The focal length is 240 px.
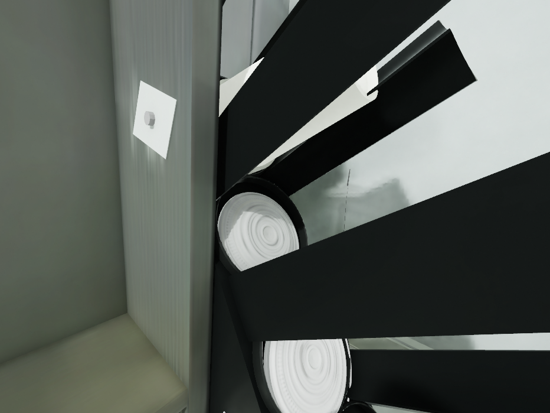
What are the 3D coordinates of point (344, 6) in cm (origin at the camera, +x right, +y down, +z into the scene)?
(3.0, -8.6, 10.3)

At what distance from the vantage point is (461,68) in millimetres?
149

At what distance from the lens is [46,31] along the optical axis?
0.18m

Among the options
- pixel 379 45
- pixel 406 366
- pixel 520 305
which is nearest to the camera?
pixel 520 305

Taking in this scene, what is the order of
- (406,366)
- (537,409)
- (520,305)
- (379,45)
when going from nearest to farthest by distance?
1. (520,305)
2. (379,45)
3. (537,409)
4. (406,366)

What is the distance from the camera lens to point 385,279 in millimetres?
102

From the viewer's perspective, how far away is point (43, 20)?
0.18m

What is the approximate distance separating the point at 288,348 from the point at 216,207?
0.408ft

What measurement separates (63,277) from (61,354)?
6.6 cm

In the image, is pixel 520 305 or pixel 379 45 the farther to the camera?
pixel 379 45

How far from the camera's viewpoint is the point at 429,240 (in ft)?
0.29

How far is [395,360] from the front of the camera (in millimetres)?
196

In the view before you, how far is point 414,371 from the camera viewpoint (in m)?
0.18

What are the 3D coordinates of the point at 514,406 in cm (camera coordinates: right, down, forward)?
(14.0, 11.7, 13.6)

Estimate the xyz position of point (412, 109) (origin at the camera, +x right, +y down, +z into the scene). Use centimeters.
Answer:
(9.9, -7.0, 17.2)

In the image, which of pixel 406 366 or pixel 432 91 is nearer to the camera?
pixel 432 91

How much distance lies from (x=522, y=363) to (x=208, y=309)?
8.26 inches

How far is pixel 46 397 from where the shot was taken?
0.565 feet

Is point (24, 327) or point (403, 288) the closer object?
point (403, 288)

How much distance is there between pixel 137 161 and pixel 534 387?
12.21 inches

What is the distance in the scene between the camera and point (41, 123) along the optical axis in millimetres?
185

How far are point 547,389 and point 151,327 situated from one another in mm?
287

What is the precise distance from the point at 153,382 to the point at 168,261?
0.331 feet
